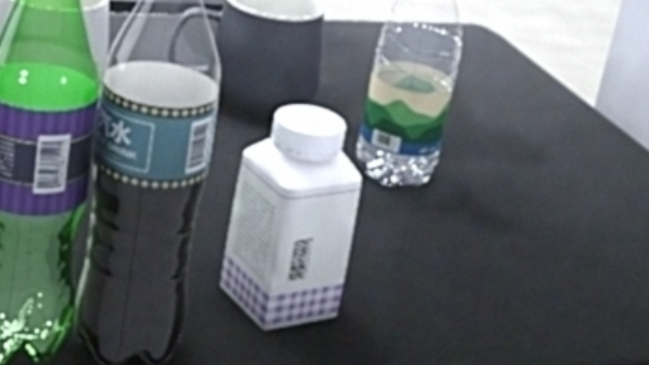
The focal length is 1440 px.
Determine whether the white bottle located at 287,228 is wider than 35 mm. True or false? true
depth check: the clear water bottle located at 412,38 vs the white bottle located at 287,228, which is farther clear water bottle
